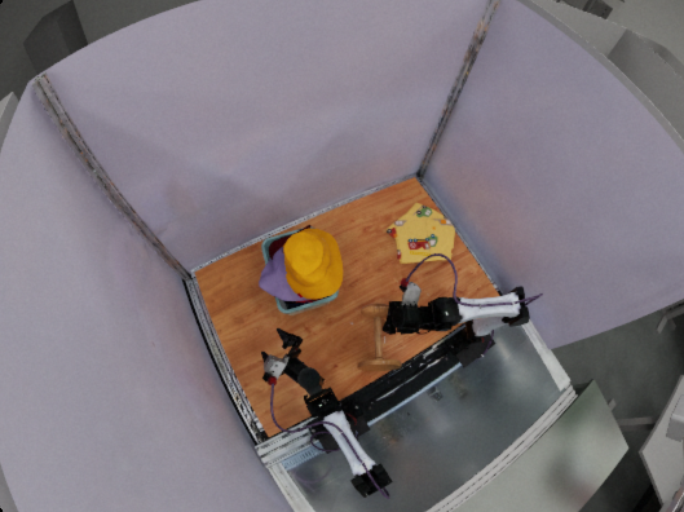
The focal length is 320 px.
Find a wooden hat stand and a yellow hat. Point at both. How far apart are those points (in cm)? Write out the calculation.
Wooden hat stand: at (374, 314), depth ≈ 111.5 cm
Yellow hat: at (314, 247), depth ≈ 96.2 cm
Difference across the image ≈ 29.1 cm
Depth difference = 111.5 - 96.2 = 15.3 cm
Straight-line distance = √(difference across the image² + depth difference²) = √(29.1² + 15.3²) = 32.9 cm
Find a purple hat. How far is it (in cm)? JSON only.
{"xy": [278, 272], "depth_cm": 100.9}
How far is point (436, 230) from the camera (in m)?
1.408
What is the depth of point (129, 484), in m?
0.261
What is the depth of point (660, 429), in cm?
120.6
